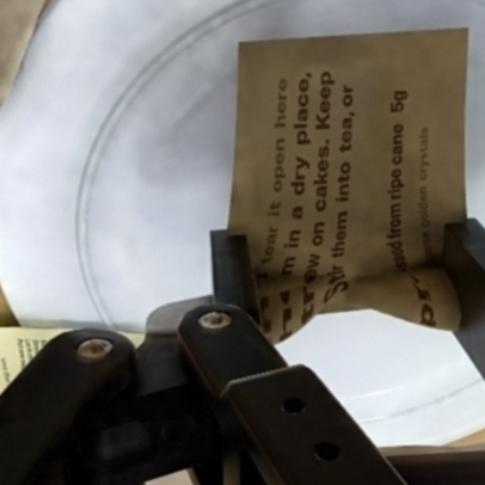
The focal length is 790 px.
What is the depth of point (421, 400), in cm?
23.6
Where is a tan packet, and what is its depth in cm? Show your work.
Location: (326, 106)
Endpoints: (231, 185), (465, 187)
Size in the image = √((465 - 231)² + (187 - 185)²) = 234 px
Actual size ≈ 4.8 cm
Distance = focal length · actual size / size in the image = 790 · 4.8 / 234 = 16.2 cm
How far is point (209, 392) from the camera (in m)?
0.107
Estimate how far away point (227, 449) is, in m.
0.102
